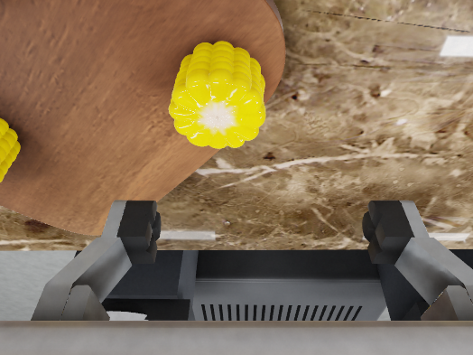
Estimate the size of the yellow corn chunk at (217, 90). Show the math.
Actual span ≈ 5.1 cm
Endpoints: (217, 42), (217, 148)
Apparent span = 148 - 42 = 106 px
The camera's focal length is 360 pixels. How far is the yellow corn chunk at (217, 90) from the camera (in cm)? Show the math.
Distance = focal length * actual span / apparent span = 360 * 5.1 / 106 = 17.3 cm
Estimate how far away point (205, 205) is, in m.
0.297
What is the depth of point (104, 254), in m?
0.112
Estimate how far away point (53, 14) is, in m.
0.166
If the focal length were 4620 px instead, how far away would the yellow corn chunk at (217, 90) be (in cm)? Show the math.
Distance = focal length * actual span / apparent span = 4620 * 5.1 / 106 = 222.3 cm
